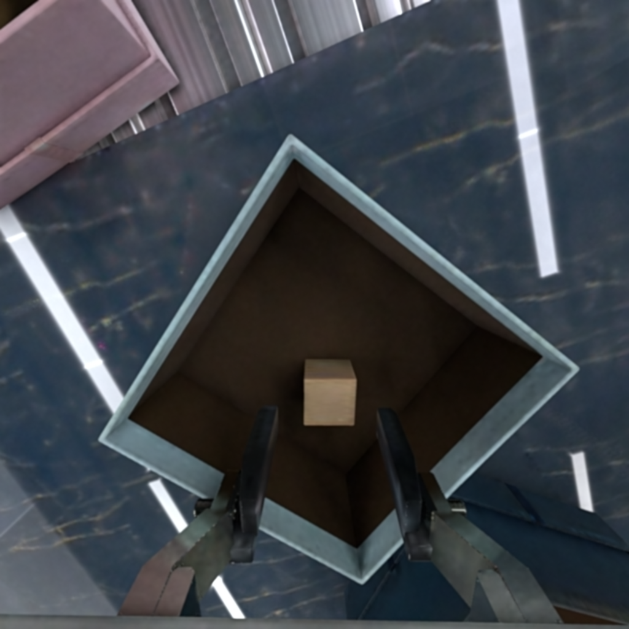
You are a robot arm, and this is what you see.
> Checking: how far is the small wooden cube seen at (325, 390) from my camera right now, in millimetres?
161 mm or so.
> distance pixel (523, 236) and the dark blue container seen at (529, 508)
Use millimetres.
The distance is about 184 mm.
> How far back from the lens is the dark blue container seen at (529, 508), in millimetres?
I'd estimate 196 mm.
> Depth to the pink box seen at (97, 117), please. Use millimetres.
It's about 143 mm away.
